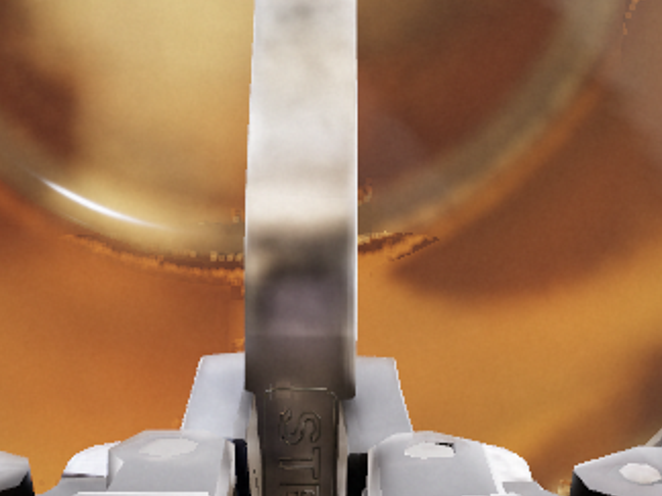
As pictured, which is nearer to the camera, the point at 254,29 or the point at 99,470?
the point at 99,470

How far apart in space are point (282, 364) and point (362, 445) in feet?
0.057

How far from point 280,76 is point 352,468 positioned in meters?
0.047

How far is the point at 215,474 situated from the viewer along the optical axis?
0.128m

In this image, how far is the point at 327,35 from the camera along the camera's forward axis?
16.6 cm

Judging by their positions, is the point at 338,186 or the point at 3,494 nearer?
the point at 3,494

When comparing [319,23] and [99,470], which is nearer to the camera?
[99,470]

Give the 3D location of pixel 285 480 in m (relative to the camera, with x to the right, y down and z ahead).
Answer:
(-0.005, 0.027, 0.164)

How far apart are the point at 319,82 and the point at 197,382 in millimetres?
37

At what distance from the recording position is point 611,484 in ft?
0.415

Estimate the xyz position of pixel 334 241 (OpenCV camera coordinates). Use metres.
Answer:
(0.000, -0.001, 0.155)

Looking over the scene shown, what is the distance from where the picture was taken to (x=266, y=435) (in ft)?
0.531

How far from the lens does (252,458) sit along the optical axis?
0.152 m

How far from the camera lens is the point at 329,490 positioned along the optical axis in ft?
0.541

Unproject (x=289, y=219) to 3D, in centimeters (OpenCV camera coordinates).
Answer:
(-0.5, -0.3, 15.5)

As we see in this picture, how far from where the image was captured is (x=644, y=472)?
129 mm

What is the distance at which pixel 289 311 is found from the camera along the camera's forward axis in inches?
6.16

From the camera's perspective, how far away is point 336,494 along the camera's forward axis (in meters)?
0.165
